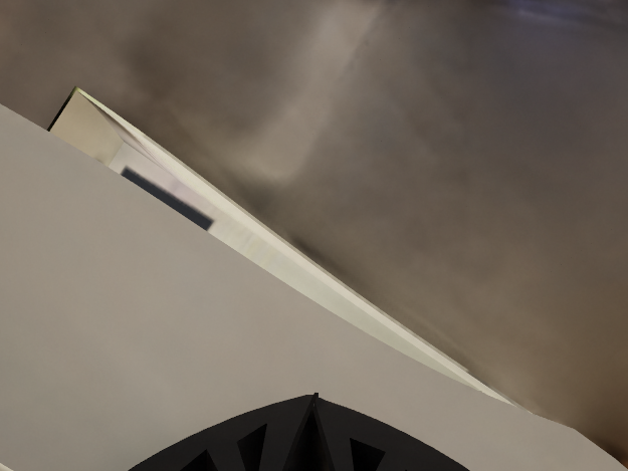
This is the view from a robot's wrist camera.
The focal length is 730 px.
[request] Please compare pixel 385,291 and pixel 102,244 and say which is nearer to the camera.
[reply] pixel 102,244
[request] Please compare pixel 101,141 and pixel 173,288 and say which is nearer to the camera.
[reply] pixel 173,288
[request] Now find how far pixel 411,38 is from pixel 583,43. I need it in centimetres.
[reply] 6.5
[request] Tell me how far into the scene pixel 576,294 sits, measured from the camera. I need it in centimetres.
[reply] 28.2
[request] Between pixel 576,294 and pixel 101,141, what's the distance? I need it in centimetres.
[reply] 18.7
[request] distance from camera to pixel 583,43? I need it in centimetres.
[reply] 27.9
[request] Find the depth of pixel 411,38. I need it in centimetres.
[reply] 27.9
